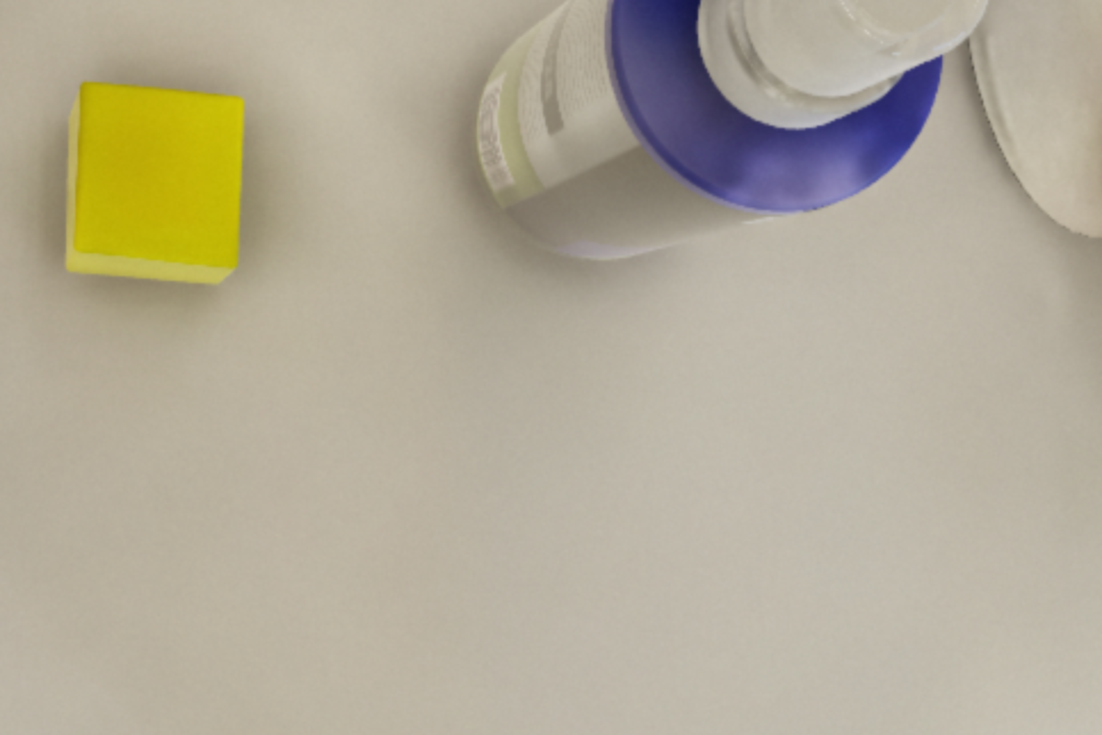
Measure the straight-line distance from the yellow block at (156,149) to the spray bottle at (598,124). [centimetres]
approximately 10.6 centimeters
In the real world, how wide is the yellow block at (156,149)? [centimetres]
approximately 3.2 centimeters
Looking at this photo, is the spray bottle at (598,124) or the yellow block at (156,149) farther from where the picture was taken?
the yellow block
